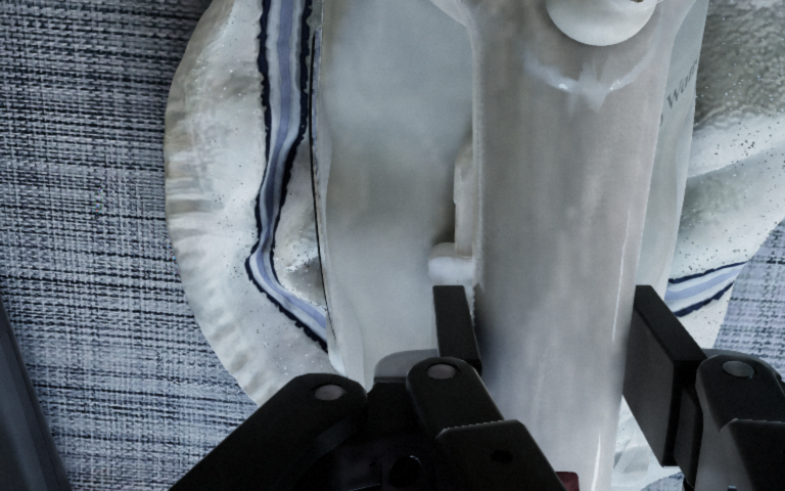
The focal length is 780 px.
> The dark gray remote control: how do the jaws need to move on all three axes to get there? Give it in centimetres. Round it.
left 17, down 11, forward 10
